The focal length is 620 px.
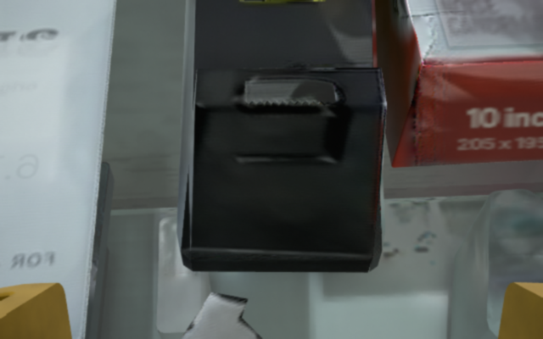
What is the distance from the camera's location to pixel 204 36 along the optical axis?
0.549 ft

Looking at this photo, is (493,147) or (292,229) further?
(493,147)

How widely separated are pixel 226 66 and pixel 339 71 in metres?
0.04

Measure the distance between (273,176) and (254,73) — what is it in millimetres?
26

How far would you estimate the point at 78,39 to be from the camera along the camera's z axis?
0.24m

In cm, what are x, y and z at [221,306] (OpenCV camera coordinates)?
(-1.4, 3.9, 17.9)

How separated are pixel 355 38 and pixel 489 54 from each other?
3.5cm

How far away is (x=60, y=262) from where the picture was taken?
0.614 feet

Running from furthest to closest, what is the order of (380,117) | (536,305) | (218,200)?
(218,200)
(380,117)
(536,305)

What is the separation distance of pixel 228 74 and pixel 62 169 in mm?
94

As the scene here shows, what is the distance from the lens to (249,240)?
169 mm

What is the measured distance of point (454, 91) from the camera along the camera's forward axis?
0.557ft

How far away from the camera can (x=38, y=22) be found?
245mm

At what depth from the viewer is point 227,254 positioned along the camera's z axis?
0.17 metres

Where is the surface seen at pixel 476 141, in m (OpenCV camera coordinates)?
(0.062, -0.009, 0.190)

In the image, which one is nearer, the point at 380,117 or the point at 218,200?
the point at 380,117

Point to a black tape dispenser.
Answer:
(289, 98)

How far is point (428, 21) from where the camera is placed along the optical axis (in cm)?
17.0
